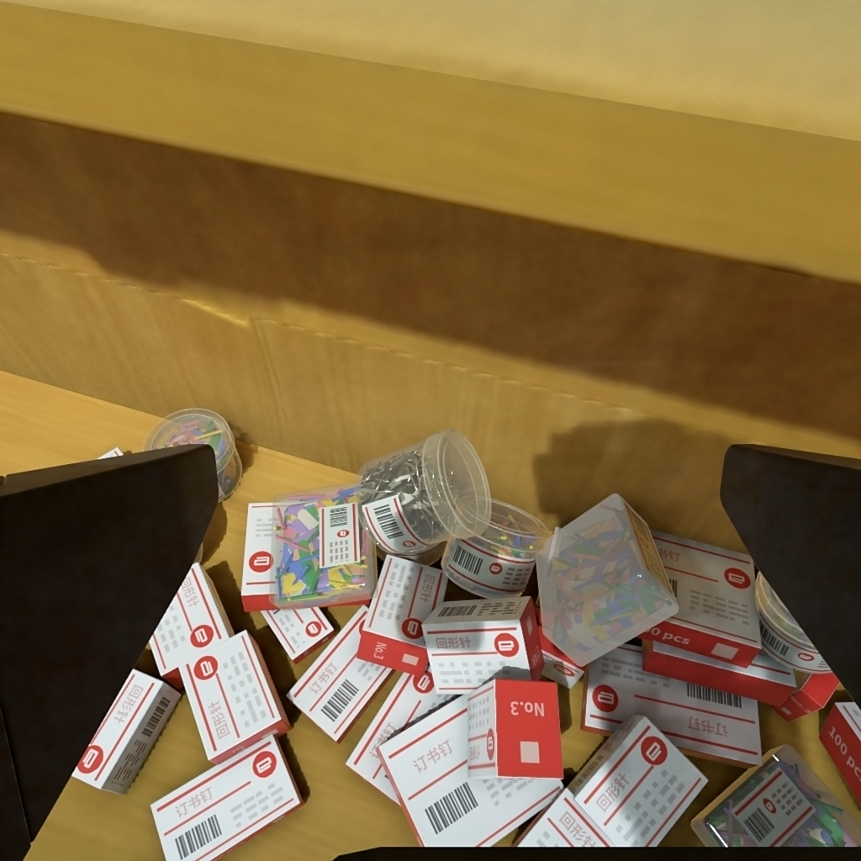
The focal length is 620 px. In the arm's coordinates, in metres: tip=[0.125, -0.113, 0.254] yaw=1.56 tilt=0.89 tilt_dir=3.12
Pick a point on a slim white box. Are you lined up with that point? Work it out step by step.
Slim white box: at (187, 822)
Spot straight below the gripper: (441, 733)
Error right in the image: about -0.124 m
Error up in the image: about -0.035 m
Image right, in the arm's axes = (cos(yaw), sin(yaw)) = (cos(1.56), sin(1.56)) = (0.011, 1.000)
Image up, in the arm's axes = (-sin(yaw), cos(yaw)) = (-1.000, 0.011)
Move = error right * image right + error up * image up = -0.124 * (0.011, 1.000) + (-0.035) * (-1.000, 0.011) = (0.034, -0.124) m
Target = tip + move = (0.125, -0.113) + (0.034, -0.124) = (0.159, -0.237) m
Distance to move = sqrt(0.034^2 + (-0.124)^2) = 0.129 m
Lined up (within 0.02 m)? 0.129 >= 0.02, so no
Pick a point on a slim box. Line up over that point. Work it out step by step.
Slim box: at (345, 677)
Spot straight below the gripper: (441, 733)
Error right in the image: about -0.052 m
Error up in the image: about 0.032 m
Image right, in the arm's axes = (cos(yaw), sin(yaw)) = (cos(1.56), sin(1.56)) = (0.011, 1.000)
Image up, in the arm's axes = (-sin(yaw), cos(yaw)) = (-1.000, 0.011)
Move = error right * image right + error up * image up = -0.052 * (0.011, 1.000) + 0.032 * (-1.000, 0.011) = (-0.033, -0.052) m
Target = tip + move = (0.125, -0.113) + (-0.033, -0.052) = (0.092, -0.165) m
Distance to move = sqrt((-0.033)^2 + (-0.052)^2) = 0.062 m
Already lined up (within 0.02 m)? 0.062 >= 0.02, so no
